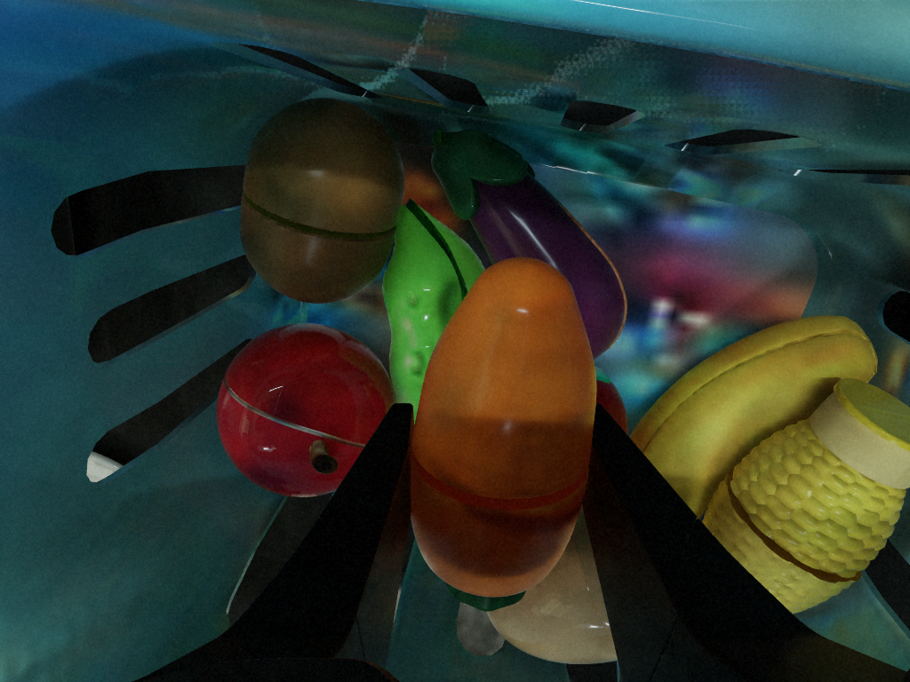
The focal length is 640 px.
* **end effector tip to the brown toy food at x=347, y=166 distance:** 7.4 cm
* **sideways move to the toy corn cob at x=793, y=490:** 7.8 cm to the right
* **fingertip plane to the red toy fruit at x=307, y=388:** 3.6 cm
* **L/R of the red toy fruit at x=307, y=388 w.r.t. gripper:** left
